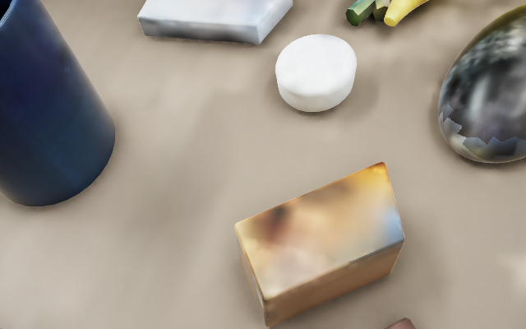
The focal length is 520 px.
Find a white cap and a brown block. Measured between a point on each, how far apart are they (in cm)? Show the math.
White cap: at (302, 71), depth: about 27.9 cm
Brown block: at (335, 259), depth: about 20.6 cm
Difference in the image plane: about 8.8 cm
Depth difference = 27.9 - 20.6 = 7.3 cm
Straight-line distance = sqrt(difference in the image plane^2 + depth difference^2) = sqrt(8.8^2 + 7.3^2) = 11.4 cm
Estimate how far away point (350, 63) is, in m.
0.279
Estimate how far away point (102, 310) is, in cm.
24.4
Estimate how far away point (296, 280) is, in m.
0.203
